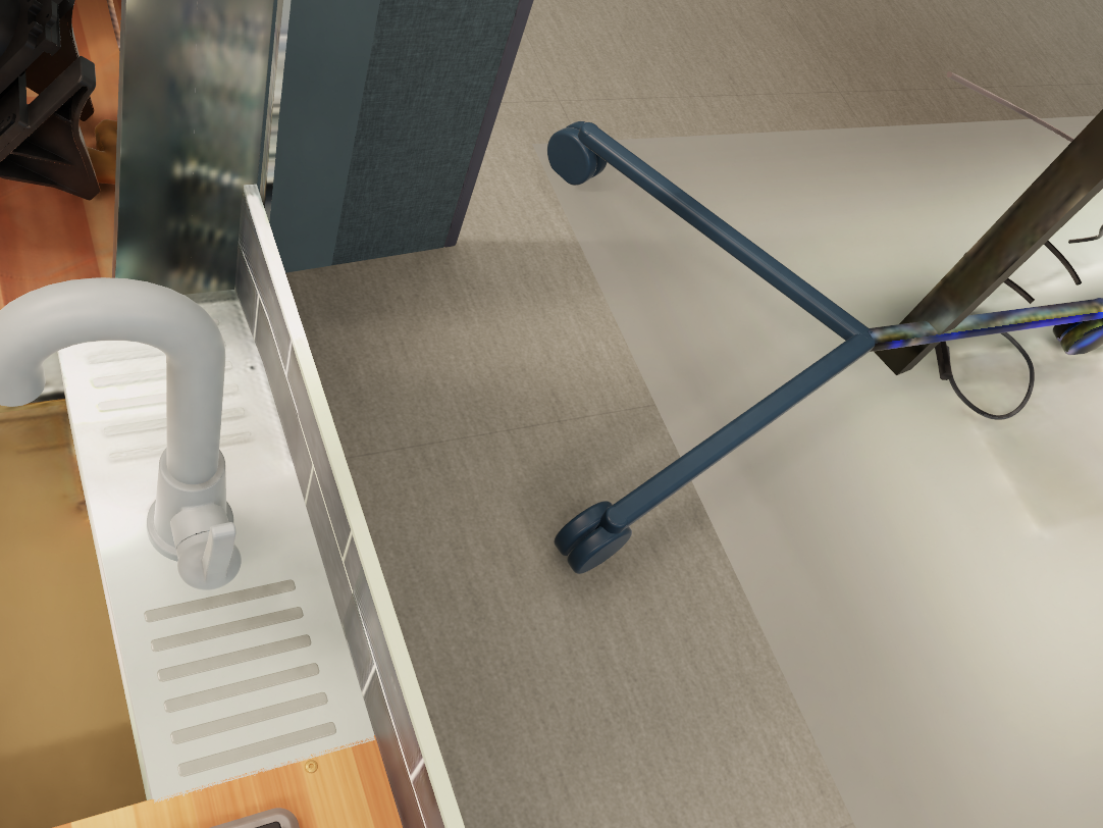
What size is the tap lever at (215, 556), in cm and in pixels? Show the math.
Real size ≈ 3.3 cm
Edges: (177, 564), (239, 552)
Size in the image = √((239 − 177)² + (564 − 552)²) = 63 px
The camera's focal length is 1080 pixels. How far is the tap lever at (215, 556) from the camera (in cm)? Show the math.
Depth = focal length × real size ÷ size in the image = 1080 × 3.3 ÷ 63 = 56.6 cm
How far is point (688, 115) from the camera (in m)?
1.88
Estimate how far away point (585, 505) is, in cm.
140.0
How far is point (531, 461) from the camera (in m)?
1.41
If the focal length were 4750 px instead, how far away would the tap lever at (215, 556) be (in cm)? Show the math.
Depth = focal length × real size ÷ size in the image = 4750 × 3.3 ÷ 63 = 248.8 cm
